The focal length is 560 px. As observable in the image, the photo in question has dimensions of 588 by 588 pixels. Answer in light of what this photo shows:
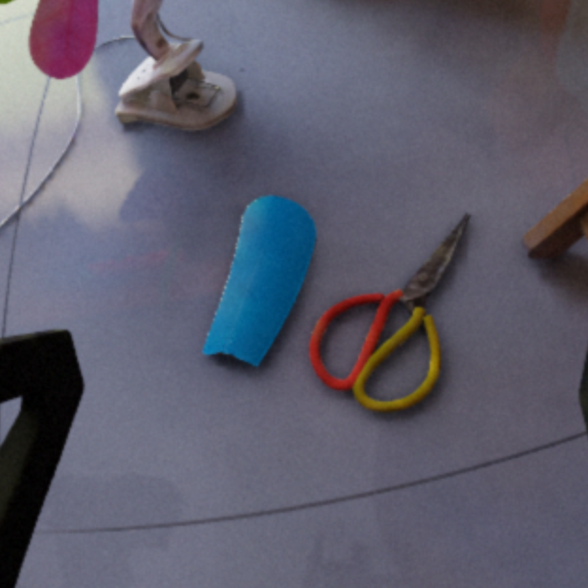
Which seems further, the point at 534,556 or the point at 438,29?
the point at 438,29

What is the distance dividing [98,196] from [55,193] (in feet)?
0.189

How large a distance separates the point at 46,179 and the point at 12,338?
55.5 centimetres

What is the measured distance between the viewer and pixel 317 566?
38.0cm

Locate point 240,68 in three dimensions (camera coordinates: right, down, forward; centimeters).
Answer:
(-7.0, -26.7, 63.2)

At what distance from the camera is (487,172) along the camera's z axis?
0.523 m

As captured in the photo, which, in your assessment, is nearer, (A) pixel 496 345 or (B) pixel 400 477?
(B) pixel 400 477

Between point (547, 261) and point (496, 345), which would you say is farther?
point (547, 261)

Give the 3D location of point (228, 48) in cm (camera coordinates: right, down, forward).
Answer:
(-8.9, -30.5, 65.4)

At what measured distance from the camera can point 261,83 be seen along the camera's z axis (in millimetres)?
615

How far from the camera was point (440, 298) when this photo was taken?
1.532 ft

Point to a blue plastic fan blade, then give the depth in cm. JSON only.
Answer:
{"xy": [245, 294], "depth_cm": 47.5}

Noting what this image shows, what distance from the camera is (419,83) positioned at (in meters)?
0.591

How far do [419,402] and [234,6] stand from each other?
58.0 centimetres

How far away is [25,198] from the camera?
0.573m

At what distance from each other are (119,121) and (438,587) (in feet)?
1.845

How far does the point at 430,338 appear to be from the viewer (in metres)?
0.444

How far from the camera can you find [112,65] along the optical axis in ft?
2.184
